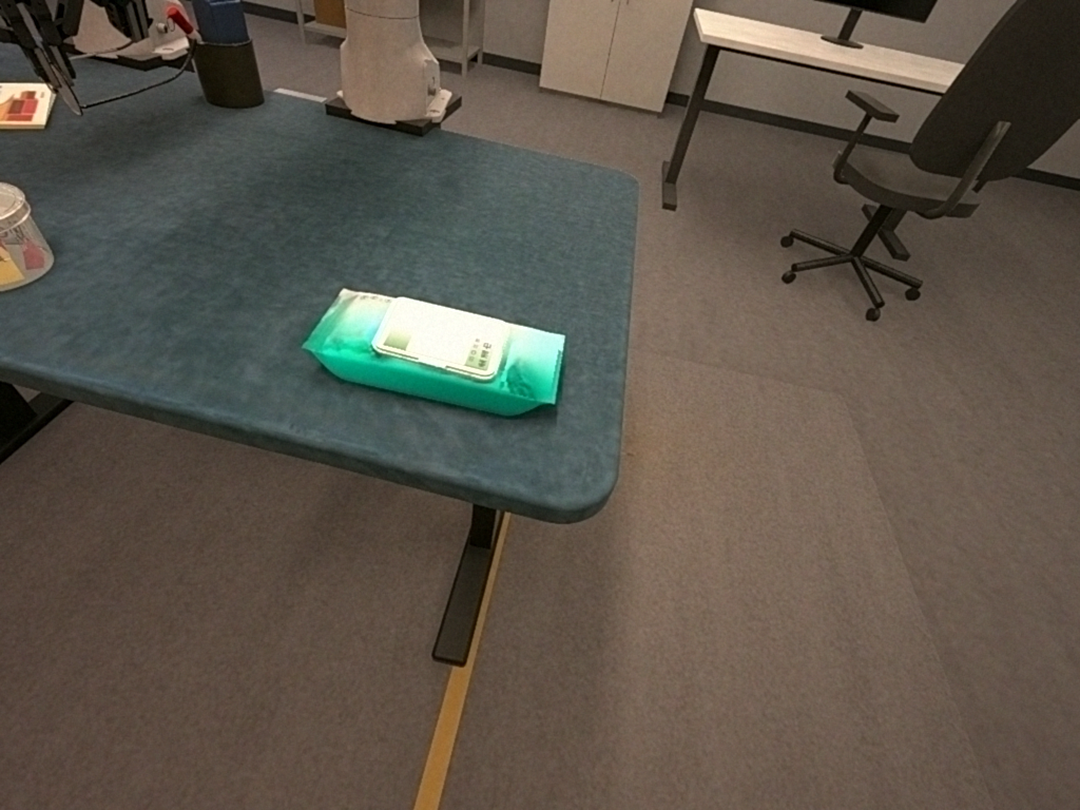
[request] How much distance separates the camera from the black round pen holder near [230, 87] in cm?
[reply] 79.7
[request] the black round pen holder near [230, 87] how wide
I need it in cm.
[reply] 9.0
